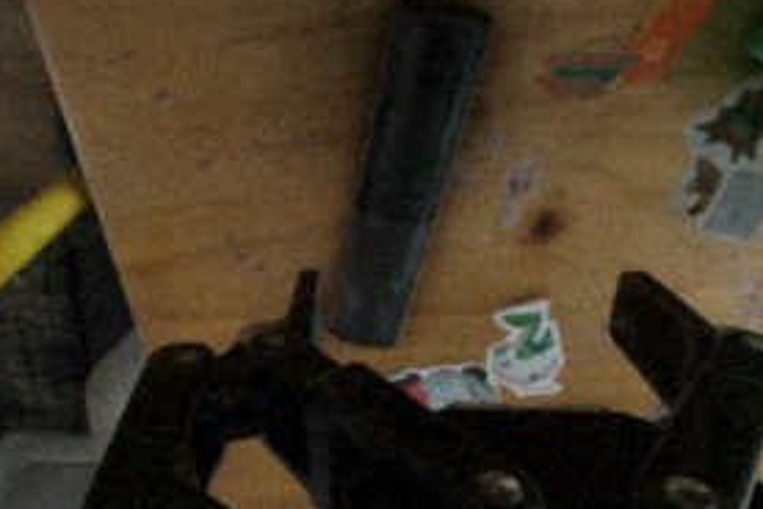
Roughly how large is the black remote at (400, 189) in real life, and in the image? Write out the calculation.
Actual size: about 14.9 cm
Edge pixels: (361, 345), (448, 0)
Size in the image = sqrt((448 - 361)^2 + (345 - 0)^2) = 356 px
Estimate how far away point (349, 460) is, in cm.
9.9
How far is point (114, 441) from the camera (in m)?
0.086
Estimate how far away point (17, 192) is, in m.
1.240
